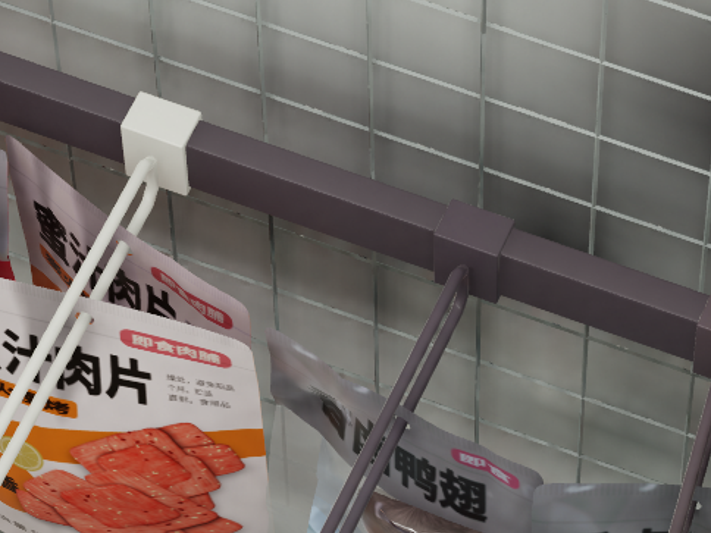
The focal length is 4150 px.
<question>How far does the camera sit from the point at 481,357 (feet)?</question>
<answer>6.1 ft</answer>
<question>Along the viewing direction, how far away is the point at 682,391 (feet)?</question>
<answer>6.0 ft</answer>
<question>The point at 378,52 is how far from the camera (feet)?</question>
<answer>5.6 ft</answer>
